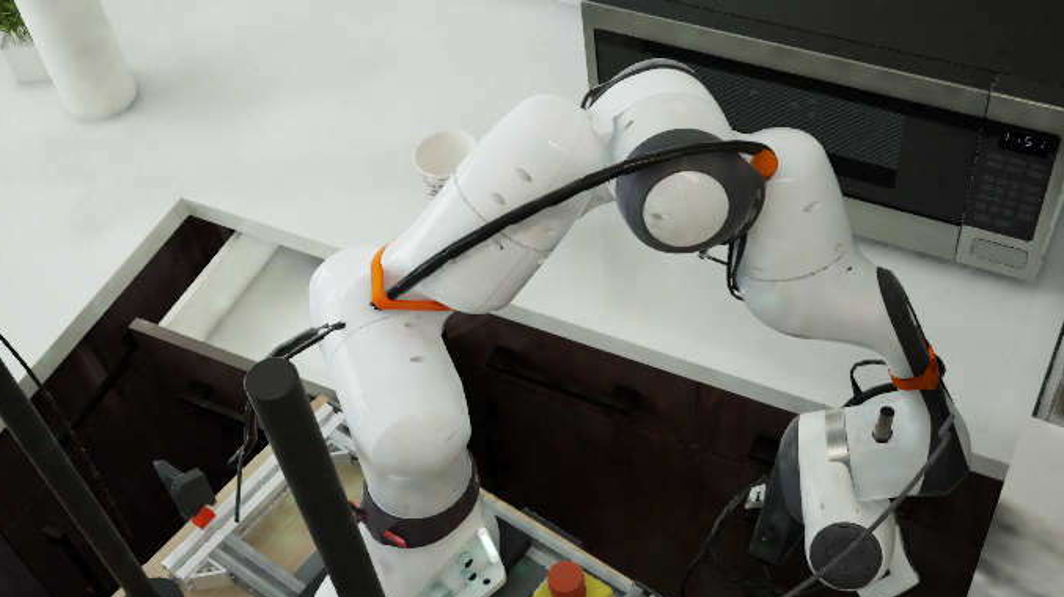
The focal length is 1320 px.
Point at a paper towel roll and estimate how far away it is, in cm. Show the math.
Location: (82, 27)
Edges: (45, 66), (114, 33)
Size in pixels = √((114 - 45)² + (66 - 33)²) = 76 px
Actual size ≈ 11.3 cm
Depth = focal length · actual size / size in pixels = 1320 · 11.3 / 76 = 196.3 cm
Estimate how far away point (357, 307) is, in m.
1.20
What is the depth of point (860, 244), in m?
1.75
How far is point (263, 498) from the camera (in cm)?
157.7
